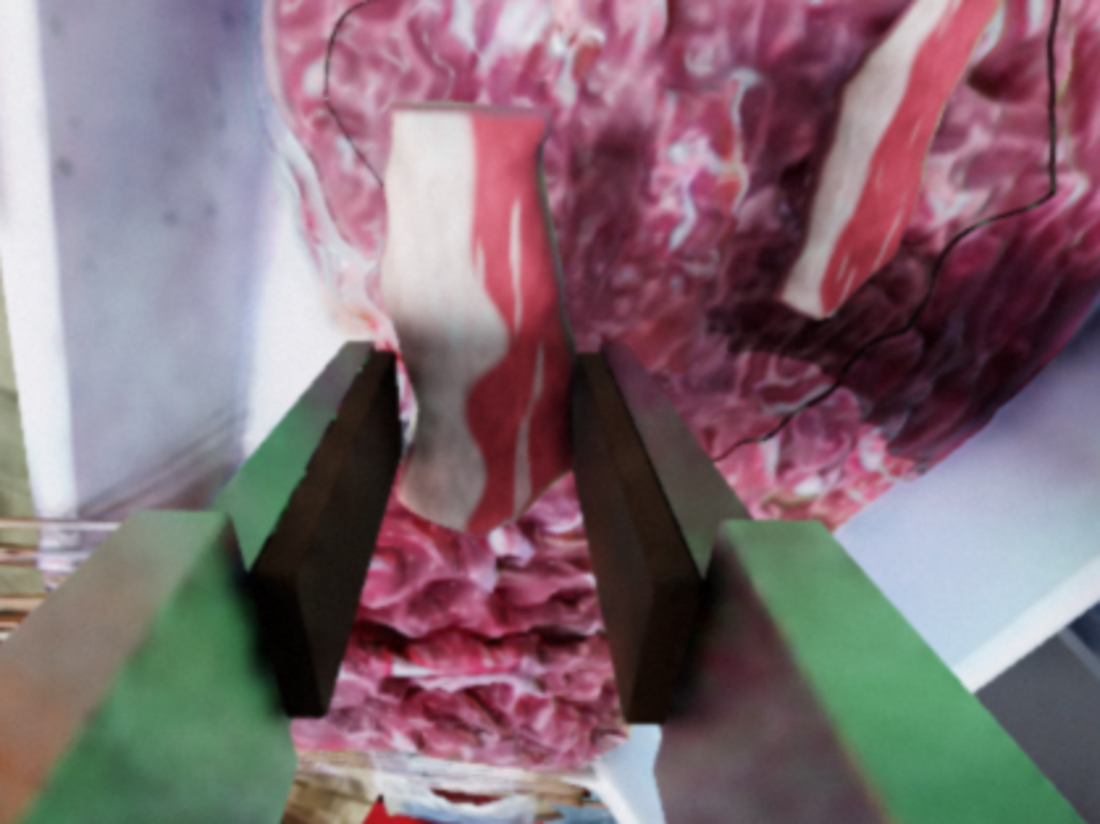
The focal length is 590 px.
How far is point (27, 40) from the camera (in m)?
0.10
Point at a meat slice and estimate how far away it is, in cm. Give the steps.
Position in the image: (460, 282)
Endpoints: (458, 102), (496, 528)
Apparent size = √((496 - 458)² + (528 - 102)²) = 428 px
Actual size ≈ 5.0 cm
Depth = focal length · actual size / apparent size = 590 · 5.0 / 428 = 6.9 cm
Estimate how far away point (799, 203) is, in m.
0.12
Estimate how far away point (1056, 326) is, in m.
0.15
